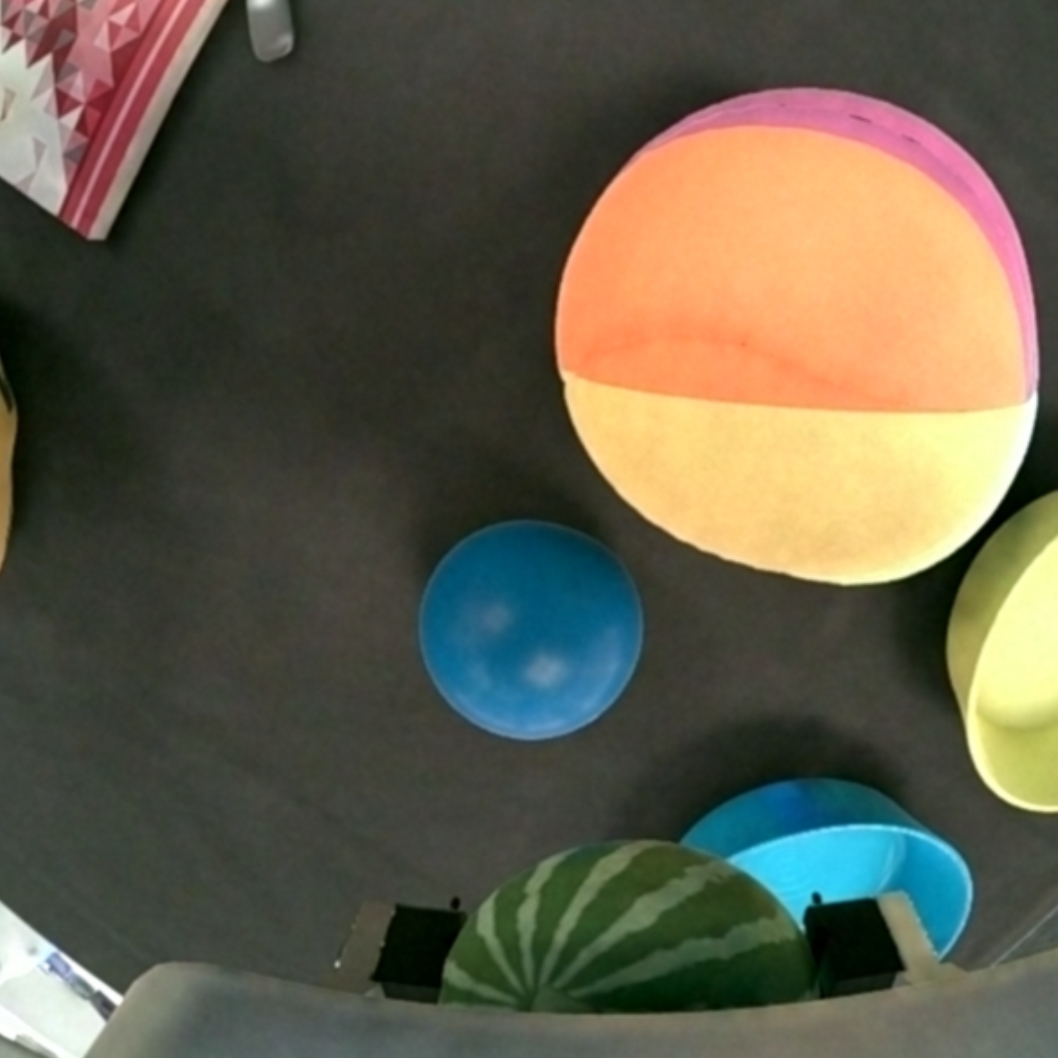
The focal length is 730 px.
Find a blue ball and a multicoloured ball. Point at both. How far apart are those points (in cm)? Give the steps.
Blue ball: pixel (517, 652), depth ≈ 16.7 cm
Multicoloured ball: pixel (808, 486), depth ≈ 11.8 cm
Gap in the image plane ≈ 7.0 cm
Depth gap = 16.7 - 11.8 = 4.9 cm
Straight-line distance = sqrt(gap in the image plane^2 + depth gap^2) = sqrt(7.0^2 + 4.9^2) = 8.5 cm
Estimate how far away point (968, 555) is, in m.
0.227
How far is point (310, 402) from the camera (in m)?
0.219
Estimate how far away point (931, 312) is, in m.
0.106
